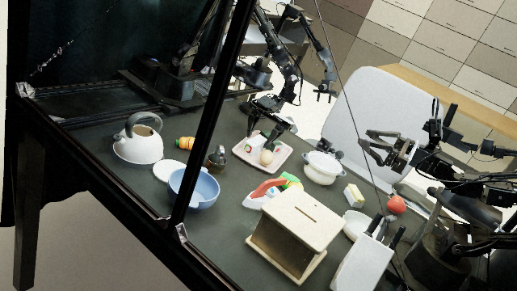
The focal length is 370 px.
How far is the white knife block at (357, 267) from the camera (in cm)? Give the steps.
Actual size ≈ 8.7 cm
Opposite edges: (343, 259), (379, 279)
Apparent size = sqrt((379 - 343)^2 + (279 - 259)^2) = 41 px
Depth = focal length * actual size / apparent size = 370 * 8.7 / 41 = 78.5 cm
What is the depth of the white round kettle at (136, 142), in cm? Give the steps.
Actual size ≈ 13.6 cm
Opposite edges: (136, 113), (136, 168)
Apparent size = 168 - 113 = 55 px
Depth = focal length * actual size / apparent size = 370 * 13.6 / 55 = 91.5 cm
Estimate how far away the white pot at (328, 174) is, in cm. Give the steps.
Actual size ≈ 12.4 cm
Opposite edges: (306, 152), (334, 180)
Apparent size = sqrt((334 - 306)^2 + (180 - 152)^2) = 40 px
Depth = focal length * actual size / apparent size = 370 * 12.4 / 40 = 114.7 cm
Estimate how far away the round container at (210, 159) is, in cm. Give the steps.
Actual size ≈ 8.2 cm
Opposite edges: (212, 173), (221, 144)
Apparent size = sqrt((221 - 212)^2 + (173 - 144)^2) = 30 px
Depth = focal length * actual size / apparent size = 370 * 8.2 / 30 = 101.1 cm
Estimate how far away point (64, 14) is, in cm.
96.4
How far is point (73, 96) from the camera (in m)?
1.081
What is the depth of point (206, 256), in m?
0.746
